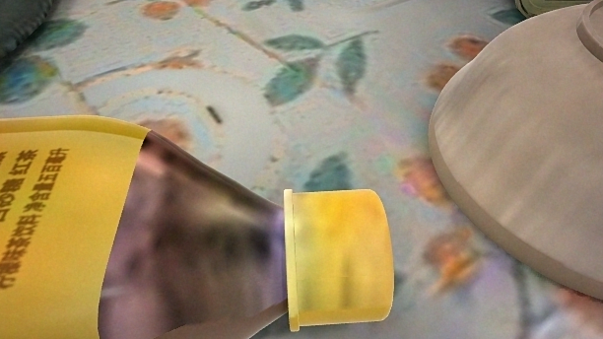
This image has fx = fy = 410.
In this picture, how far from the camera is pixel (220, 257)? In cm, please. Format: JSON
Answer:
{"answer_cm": 7.9}
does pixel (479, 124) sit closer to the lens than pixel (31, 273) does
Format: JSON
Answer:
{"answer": false}
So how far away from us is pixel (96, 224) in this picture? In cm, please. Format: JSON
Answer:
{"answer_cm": 7.3}
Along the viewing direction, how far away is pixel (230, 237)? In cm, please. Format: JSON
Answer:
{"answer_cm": 8.2}
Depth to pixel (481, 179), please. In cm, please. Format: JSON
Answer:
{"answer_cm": 12.9}
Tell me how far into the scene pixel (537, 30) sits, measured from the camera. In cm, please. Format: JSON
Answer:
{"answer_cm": 13.2}
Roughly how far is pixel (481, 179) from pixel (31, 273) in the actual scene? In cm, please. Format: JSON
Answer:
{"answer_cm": 11.9}
